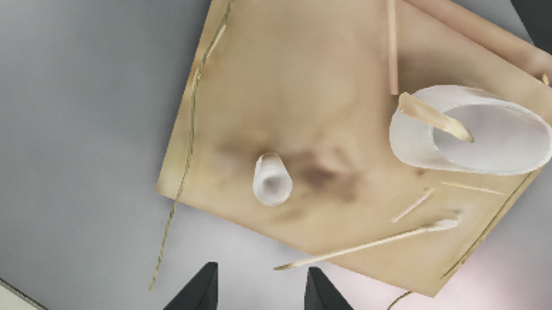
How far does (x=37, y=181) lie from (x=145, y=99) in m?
0.08

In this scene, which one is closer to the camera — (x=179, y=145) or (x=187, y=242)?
(x=179, y=145)

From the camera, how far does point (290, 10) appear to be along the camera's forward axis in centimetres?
15.4

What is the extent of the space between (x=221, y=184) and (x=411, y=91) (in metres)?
0.10

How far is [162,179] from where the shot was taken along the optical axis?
18.1cm

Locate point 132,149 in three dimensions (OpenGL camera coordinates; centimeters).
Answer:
(-7.3, 0.3, -18.8)

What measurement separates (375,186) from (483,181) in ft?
0.18

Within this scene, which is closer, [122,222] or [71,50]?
[71,50]

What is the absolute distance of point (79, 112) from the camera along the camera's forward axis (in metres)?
0.18

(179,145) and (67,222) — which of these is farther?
(67,222)

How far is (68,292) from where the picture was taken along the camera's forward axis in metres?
0.22

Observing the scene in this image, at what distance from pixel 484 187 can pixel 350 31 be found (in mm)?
104

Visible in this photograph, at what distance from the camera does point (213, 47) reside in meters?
0.16

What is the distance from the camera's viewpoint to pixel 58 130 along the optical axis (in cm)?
18.5

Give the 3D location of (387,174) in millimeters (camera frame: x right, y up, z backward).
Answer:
(55, -10, -181)

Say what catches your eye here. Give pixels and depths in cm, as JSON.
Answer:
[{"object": "thin stick", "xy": [391, 6], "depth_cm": 15.1}, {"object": "wooden stick", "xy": [412, 106], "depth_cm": 8.6}, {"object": "long thin rod", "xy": [436, 227], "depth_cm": 18.7}, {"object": "short white hollow cylinder", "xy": [266, 174], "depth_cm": 14.4}]

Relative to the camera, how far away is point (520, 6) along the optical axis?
73.0cm

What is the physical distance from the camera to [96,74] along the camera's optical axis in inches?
6.89
